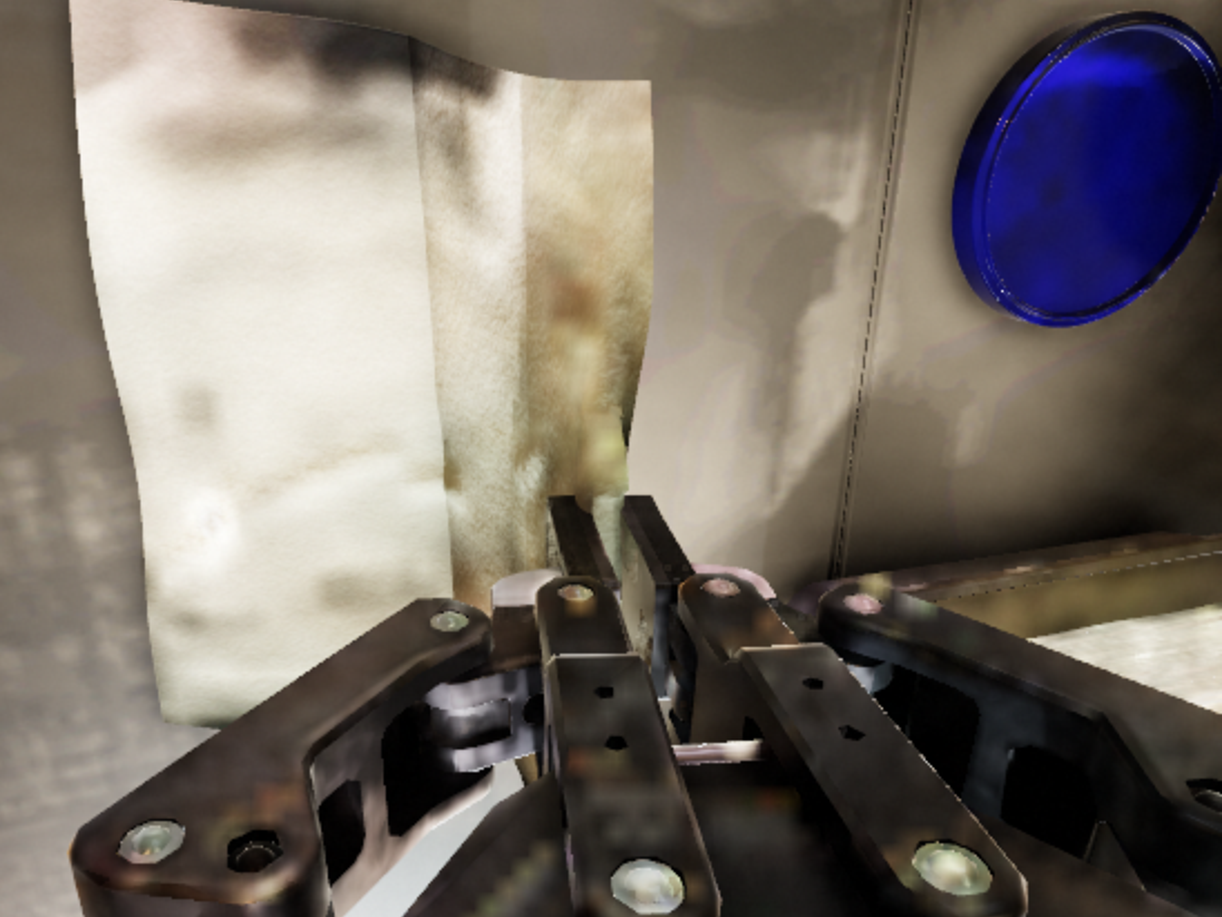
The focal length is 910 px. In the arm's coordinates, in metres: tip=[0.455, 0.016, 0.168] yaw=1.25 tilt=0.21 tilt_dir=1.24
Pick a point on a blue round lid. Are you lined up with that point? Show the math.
Blue round lid: at (1116, 201)
Spot straight below the gripper: (480, 409)
Gap right in the picture ~ 0.196 m
Gap up in the picture ~ 0.051 m
Picture right, in the arm's axes = (cos(yaw), sin(yaw)) = (cos(1.25), sin(1.25)) = (0.315, 0.949)
Picture up, in the arm's axes = (-sin(yaw), cos(yaw)) = (-0.949, 0.315)
Move = gap right * picture right + gap up * picture up = 0.196 * (0.315, 0.949) + 0.051 * (-0.949, 0.315) = (0.013, 0.202) m
Goal = tip + move = (0.455, 0.016) + (0.013, 0.202) = (0.468, 0.218) m
Length of the move = sqrt(0.013**2 + 0.202**2) = 0.202 m
Lined up (within 0.02 m)? 0.202 >= 0.02, so no
